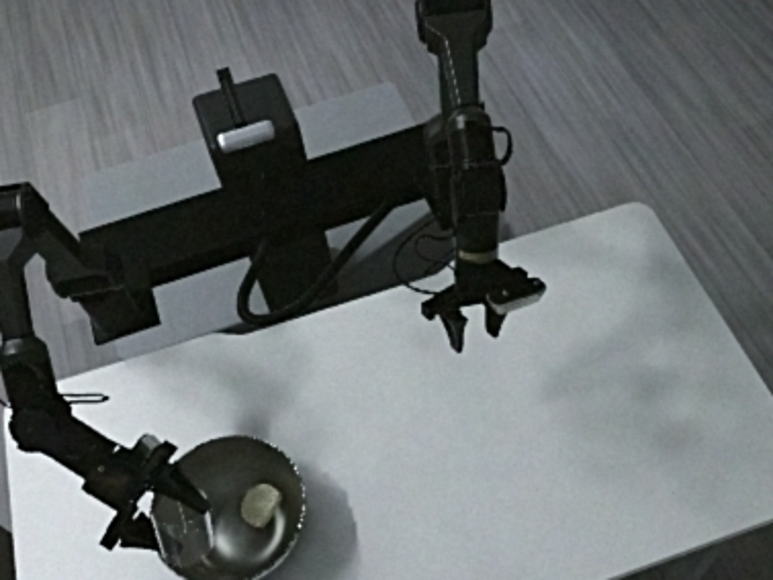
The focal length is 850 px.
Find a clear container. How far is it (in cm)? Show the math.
Location: (178, 527)
Endpoints: (173, 565), (188, 508)
Span in pixels = √((188 - 173)² + (565 - 508)²) = 59 px
Physical span ≈ 7.1 cm
Depth = focal length · physical span / span in pixels = 850 · 7.1 / 59 = 102.3 cm
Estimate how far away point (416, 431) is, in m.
1.32
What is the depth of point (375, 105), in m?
2.30
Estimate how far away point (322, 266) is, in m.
1.87
